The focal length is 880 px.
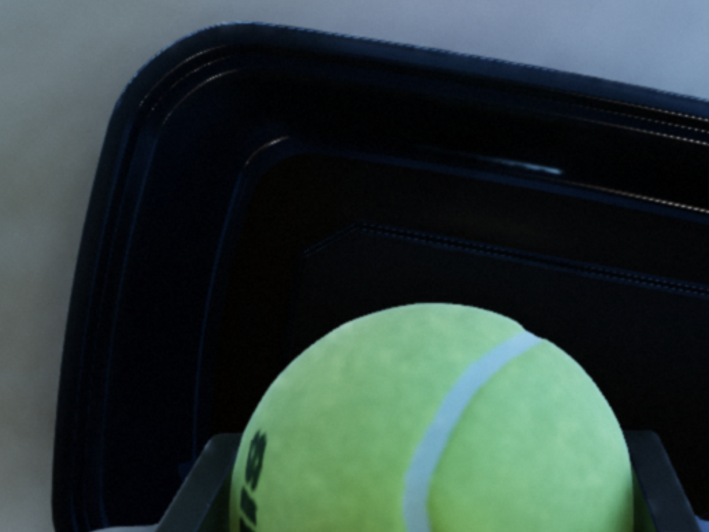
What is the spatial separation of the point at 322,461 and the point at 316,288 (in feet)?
0.42

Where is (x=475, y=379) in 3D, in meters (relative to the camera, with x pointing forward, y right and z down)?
(0.123, 0.017, 0.016)

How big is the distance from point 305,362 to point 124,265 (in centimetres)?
9.4

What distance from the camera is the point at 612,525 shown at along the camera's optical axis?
121mm

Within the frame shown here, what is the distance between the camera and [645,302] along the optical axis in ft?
0.77

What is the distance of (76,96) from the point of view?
0.847 feet

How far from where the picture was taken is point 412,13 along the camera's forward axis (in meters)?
0.24

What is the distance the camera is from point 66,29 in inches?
10.15

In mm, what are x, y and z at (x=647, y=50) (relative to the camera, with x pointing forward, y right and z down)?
(236, 81, -59)

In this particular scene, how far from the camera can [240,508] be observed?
0.13 meters

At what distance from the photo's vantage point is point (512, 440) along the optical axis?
0.12 m

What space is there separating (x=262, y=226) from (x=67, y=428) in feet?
0.24

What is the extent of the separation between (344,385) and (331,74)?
0.10 meters

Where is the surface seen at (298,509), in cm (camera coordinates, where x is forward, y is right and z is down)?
(11.9, -0.7, 3.3)

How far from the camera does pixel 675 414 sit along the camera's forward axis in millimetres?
233

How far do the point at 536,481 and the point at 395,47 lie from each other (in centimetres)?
11.7

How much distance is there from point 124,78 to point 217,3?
0.03 metres

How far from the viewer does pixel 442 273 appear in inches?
9.48
